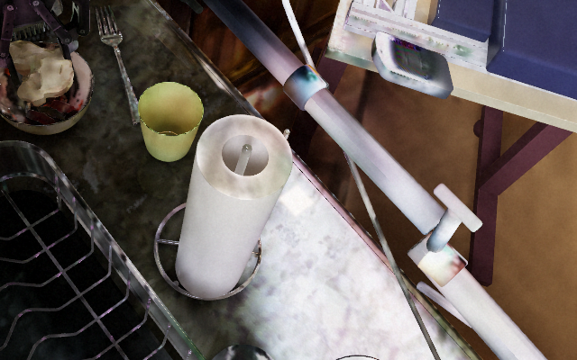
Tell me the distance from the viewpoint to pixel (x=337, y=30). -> Pixel (x=337, y=30) lies at roughly 1115 millimetres from the camera.
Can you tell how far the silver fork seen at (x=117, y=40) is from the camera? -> The silver fork seen at (x=117, y=40) is at a depth of 852 millimetres.
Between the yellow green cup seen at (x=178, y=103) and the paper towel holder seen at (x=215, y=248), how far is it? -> A string stretched from the paper towel holder seen at (x=215, y=248) to the yellow green cup seen at (x=178, y=103) would measure 270 millimetres.
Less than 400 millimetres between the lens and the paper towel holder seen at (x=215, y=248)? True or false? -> False
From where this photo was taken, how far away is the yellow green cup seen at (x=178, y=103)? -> Looking through the camera, the yellow green cup seen at (x=178, y=103) is about 776 millimetres away.
